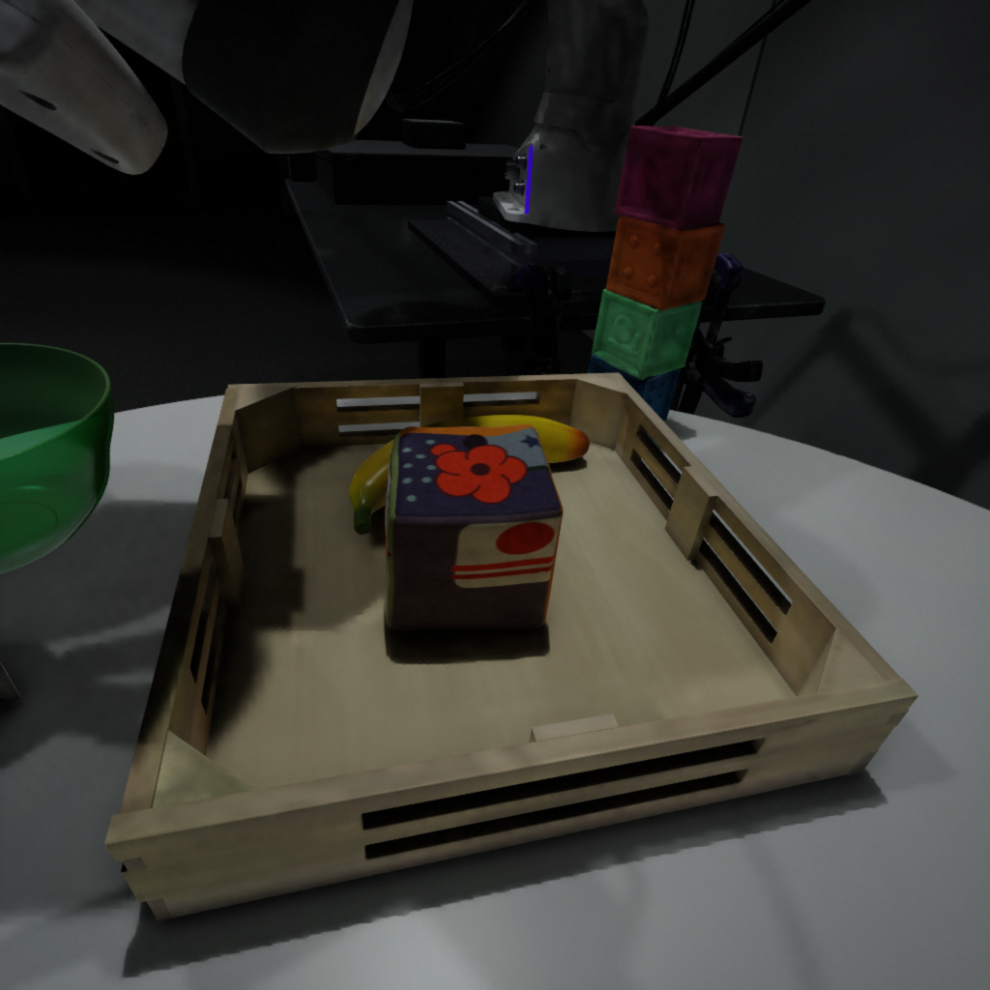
[request] I'd like to know the width of the colourful activity cube.
[reply] 78 mm or so.
[request] Does the width of the orange block at column 647, row 265 exceed 36 mm?
[reply] yes
[request] What's the grasp width for the pink block at column 692, row 181?
[reply] About 74 mm across.
[request] Which is closest to the camera between the wooden tray and the orange block at column 647, row 265?
[reply] the wooden tray
[request] Estimate, in the real 3D scene, the distance from the green block at column 646, row 354 to the pink block at column 692, row 181.
[reply] That's roughly 115 mm.
[request] Measure the orange block at column 647, row 265 for me, longest side.
[reply] About 74 mm.
[request] What's farther from the viewpoint: the pink block at column 692, row 181 or the colourful activity cube?
[reply] That's the pink block.
